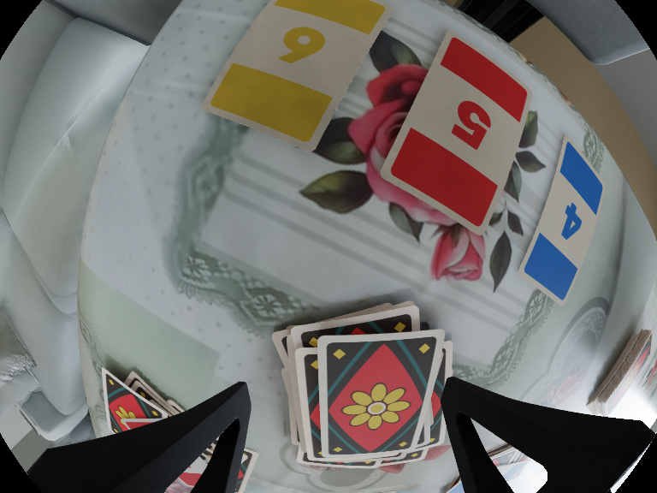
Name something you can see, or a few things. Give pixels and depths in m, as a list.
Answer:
- cards (118, 405): 0.114 m
- card (470, 97): 0.090 m

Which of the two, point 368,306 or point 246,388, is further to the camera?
point 368,306

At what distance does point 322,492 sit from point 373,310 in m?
0.167

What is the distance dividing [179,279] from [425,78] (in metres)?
0.140

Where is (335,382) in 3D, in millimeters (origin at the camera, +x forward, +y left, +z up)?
(102, -3, -59)

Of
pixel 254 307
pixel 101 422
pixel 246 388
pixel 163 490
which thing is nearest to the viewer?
pixel 163 490

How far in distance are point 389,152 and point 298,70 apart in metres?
0.051

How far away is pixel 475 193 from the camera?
97 millimetres

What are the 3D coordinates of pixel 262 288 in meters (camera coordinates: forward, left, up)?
(0.106, 0.028, -0.017)

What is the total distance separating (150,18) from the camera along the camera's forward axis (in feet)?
1.040

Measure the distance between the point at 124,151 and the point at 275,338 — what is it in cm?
11.7

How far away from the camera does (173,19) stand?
8.1 centimetres

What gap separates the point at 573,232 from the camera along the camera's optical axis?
0.100 m

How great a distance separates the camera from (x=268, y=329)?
0.359ft

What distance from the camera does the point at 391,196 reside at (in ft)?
0.326

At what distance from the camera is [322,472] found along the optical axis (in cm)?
13.0

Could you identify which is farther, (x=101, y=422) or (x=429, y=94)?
(x=101, y=422)

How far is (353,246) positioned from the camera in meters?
0.103
